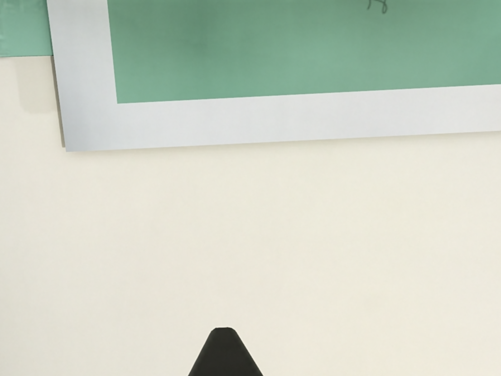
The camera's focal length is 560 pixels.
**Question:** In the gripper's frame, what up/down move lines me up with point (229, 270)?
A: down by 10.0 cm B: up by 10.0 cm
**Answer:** A

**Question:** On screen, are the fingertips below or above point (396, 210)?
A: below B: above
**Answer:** A

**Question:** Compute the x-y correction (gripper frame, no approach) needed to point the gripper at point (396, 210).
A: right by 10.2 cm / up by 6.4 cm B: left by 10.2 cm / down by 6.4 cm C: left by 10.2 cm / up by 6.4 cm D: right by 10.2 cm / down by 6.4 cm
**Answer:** D

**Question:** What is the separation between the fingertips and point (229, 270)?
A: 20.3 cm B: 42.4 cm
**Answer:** A

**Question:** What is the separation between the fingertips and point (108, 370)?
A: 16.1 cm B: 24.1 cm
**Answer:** B

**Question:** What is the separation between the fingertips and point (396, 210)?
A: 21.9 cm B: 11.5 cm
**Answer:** A

